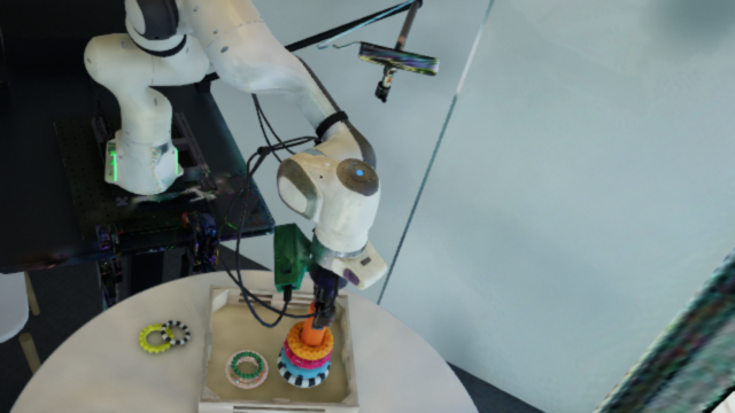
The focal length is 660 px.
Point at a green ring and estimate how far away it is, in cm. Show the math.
Pixel: (241, 375)
Edge pixels: (232, 369), (262, 361)
Apparent span = sqrt((262 - 232)**2 + (369 - 361)**2) = 31 px
Real span ~ 6.2 cm
Distance = focal length * real span / apparent span = 660 * 6.2 / 31 = 132.0 cm
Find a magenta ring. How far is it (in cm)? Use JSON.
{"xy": [314, 363], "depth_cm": 125.1}
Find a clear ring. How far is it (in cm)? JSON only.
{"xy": [254, 382], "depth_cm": 128.4}
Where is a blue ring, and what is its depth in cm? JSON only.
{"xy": [308, 374], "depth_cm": 126.6}
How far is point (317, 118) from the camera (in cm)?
112.2
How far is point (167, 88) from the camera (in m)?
2.02
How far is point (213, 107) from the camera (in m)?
2.00
